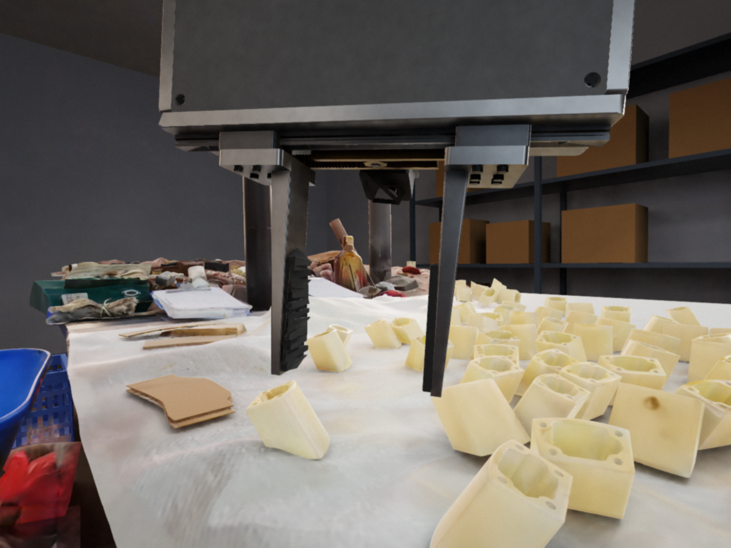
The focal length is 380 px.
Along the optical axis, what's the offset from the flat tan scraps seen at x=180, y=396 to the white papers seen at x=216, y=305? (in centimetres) 46.7
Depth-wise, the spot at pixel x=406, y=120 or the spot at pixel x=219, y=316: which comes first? spot at pixel x=406, y=120
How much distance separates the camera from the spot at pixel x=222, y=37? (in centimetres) 14.3
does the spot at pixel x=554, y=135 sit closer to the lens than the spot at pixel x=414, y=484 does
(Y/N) Y
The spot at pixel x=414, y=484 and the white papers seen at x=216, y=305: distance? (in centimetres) 66.0
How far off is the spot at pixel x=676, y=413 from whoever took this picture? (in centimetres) 19.2
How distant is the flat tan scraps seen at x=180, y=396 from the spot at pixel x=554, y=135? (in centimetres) 29.7
